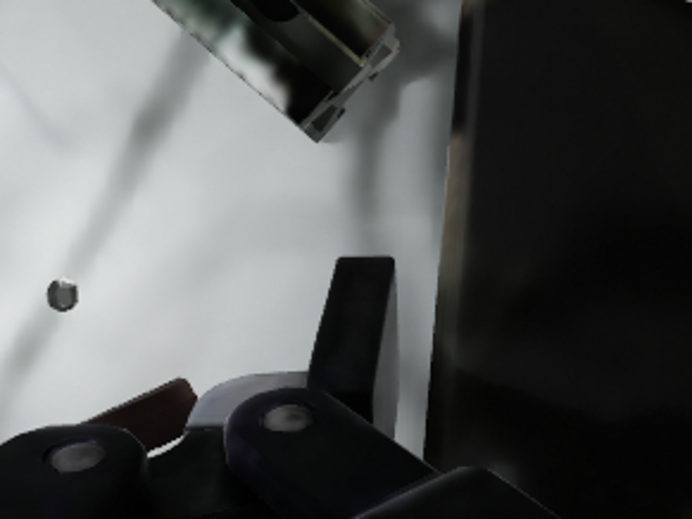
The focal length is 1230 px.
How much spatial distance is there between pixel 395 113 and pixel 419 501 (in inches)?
4.14

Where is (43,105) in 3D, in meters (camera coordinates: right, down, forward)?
(-0.047, -0.024, 0.202)

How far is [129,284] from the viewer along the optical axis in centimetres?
19.9

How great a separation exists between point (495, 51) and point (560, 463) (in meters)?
0.050

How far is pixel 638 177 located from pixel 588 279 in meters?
0.014

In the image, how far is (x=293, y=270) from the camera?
19.6 cm

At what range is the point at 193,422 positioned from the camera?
130 millimetres

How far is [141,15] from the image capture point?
0.200 m

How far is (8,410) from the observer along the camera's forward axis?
0.201m

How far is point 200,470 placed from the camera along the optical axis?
0.399ft

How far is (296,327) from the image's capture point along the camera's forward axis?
0.642 ft

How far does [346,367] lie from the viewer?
0.132m

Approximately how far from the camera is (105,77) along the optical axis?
20.0 centimetres

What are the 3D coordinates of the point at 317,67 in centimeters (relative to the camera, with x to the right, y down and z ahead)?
(-0.4, -2.8, 18.2)

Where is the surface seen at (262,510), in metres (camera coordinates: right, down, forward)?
(-0.007, 0.023, 0.116)

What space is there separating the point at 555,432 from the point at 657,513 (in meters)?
0.016
